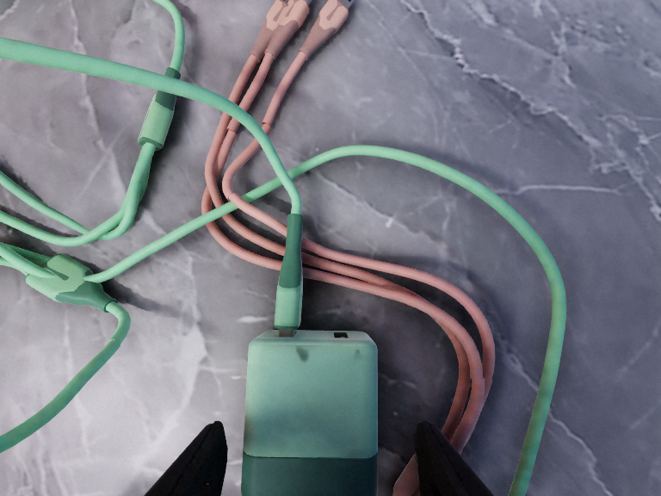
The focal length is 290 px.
* **hand lateral shift for the green charging cable at (546, 257):** 7.0 cm to the right
* **Euclidean distance to point (582, 468) from fingertips:** 9.9 cm
* **fingertips to point (74, 3):** 21.0 cm
* **point (587, 71) lateral offset from jaws:** 11.8 cm to the right
* **depth to the green charging cable at (546, 257):** 9.1 cm
* **required vertical TCP shift to the green charging cable at (546, 257), wrist frame:** 5.2 cm up
